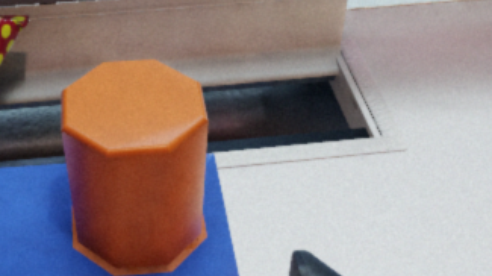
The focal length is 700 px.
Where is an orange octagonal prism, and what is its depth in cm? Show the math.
Pixel: (126, 200)
Edges: (130, 60), (144, 266)
Apparent size = √((144 − 130)² + (266 − 60)²) = 206 px
True size ≈ 3.1 cm
Distance = focal length × true size ÷ apparent size = 700 × 3.1 ÷ 206 = 10.5 cm
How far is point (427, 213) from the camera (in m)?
0.418
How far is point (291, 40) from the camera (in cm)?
50.2
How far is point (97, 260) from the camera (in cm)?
11.2
